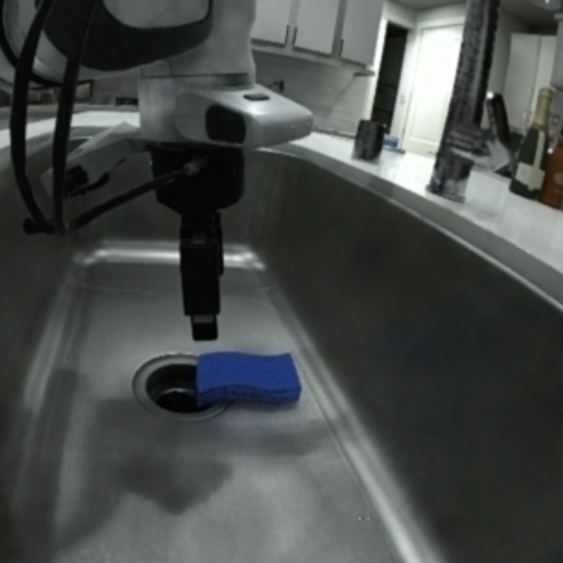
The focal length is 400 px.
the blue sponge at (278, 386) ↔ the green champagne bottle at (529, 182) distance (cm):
88.8
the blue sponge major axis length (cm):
11.3
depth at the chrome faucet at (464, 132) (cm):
33.6
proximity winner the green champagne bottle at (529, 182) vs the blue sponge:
blue sponge
